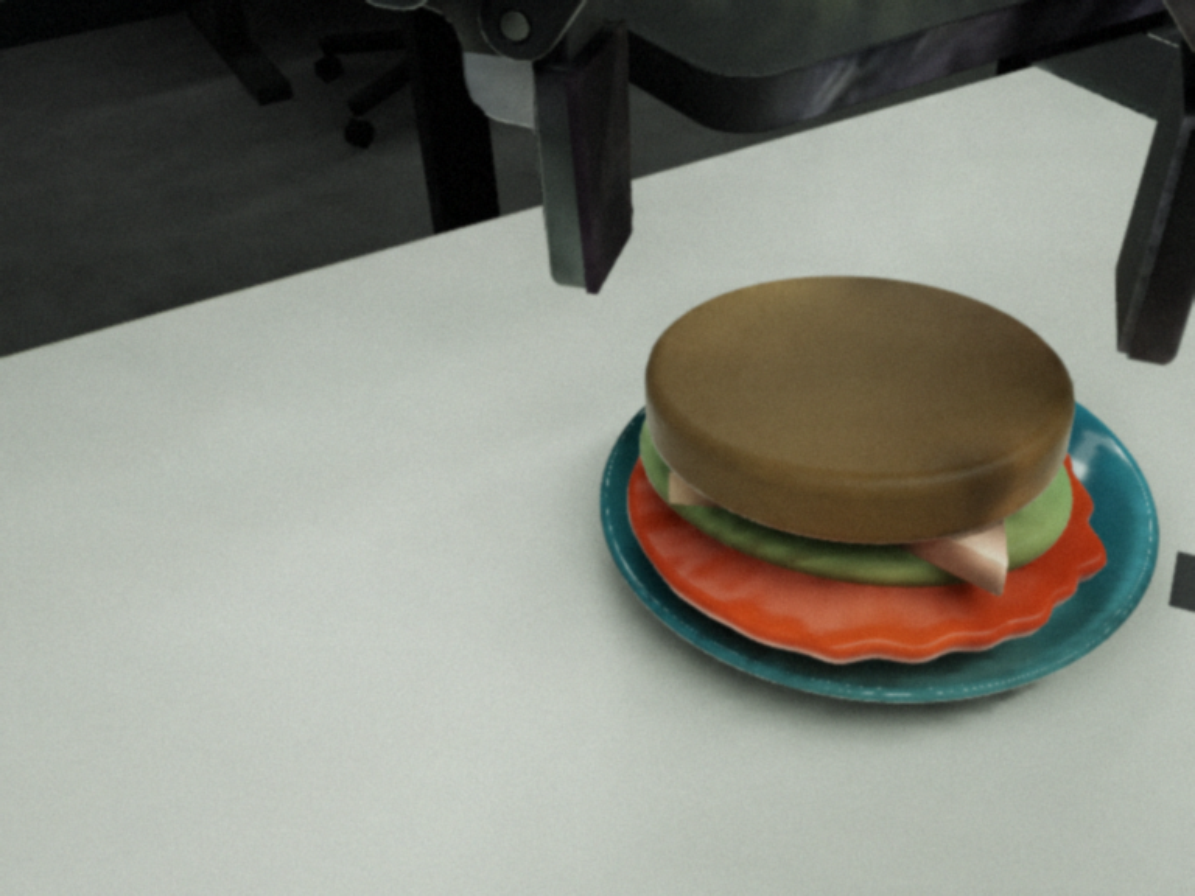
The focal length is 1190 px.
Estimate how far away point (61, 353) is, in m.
0.29
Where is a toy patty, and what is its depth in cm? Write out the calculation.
Location: (923, 417)
Endpoints: (645, 409), (1074, 409)
Apparent size = 1074 - 645 = 429 px
Physical size ≈ 6.5 cm
Distance from the camera = focal length * physical size / apparent size = 1190 * 6.5 / 429 = 18.0 cm
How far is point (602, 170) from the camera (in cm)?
18.6
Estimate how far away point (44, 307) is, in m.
1.83
